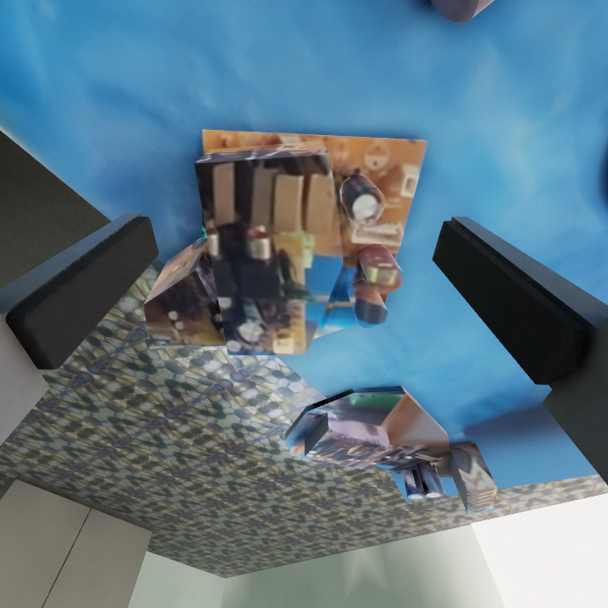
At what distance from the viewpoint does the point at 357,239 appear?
5.10 inches

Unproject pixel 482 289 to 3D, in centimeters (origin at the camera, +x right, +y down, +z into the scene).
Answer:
(3.8, -0.4, 6.5)

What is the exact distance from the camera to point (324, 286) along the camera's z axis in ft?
0.381

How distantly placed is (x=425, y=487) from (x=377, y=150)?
0.242m

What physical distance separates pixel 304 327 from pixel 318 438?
4.59 inches

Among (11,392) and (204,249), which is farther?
(204,249)

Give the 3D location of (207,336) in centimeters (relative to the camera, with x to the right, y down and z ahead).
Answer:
(-4.3, 1.3, 12.3)

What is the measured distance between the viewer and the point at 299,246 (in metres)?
0.104

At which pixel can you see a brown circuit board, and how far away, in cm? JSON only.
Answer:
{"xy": [314, 216], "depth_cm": 10.0}

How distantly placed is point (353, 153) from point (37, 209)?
0.444 m

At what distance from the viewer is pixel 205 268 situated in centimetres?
11.3

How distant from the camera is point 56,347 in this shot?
1.90 inches

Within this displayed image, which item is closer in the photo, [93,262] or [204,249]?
[93,262]

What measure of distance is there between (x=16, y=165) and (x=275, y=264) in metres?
0.424

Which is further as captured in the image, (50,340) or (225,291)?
(225,291)

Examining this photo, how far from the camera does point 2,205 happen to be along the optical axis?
1.111 ft

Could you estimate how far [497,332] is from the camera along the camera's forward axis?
0.200ft

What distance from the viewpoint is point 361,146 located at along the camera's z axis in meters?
0.106
